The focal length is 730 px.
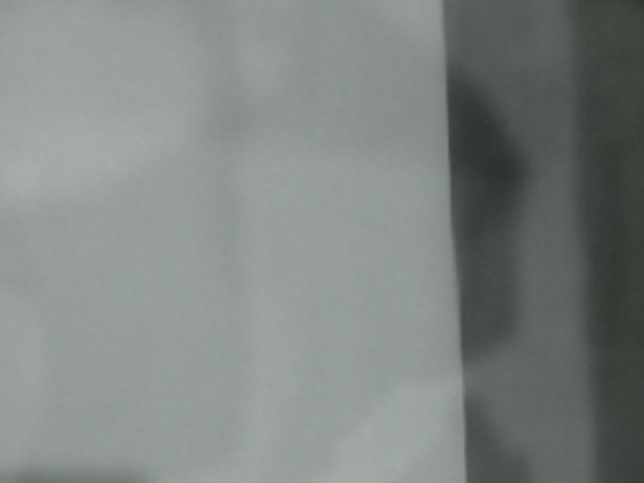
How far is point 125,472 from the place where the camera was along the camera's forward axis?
242 millimetres

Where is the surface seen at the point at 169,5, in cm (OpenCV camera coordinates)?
(-5.5, -8.3, 27.9)

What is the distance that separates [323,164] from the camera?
0.307 metres

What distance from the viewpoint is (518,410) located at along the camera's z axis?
13.85 inches

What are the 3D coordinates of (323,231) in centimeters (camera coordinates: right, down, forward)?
(0.1, -0.3, 30.2)

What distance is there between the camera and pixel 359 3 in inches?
13.00

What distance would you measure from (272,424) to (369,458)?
0.163 feet

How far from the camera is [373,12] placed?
0.334 m

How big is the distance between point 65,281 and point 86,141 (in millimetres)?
48

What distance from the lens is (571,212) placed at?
393 mm

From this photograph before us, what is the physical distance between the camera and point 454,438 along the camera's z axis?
0.326 m

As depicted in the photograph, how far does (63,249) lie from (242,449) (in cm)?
9.6

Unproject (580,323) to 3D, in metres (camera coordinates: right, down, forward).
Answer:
(0.139, 0.045, 0.387)

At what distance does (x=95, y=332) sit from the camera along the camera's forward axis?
0.245 m

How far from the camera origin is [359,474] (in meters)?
0.295
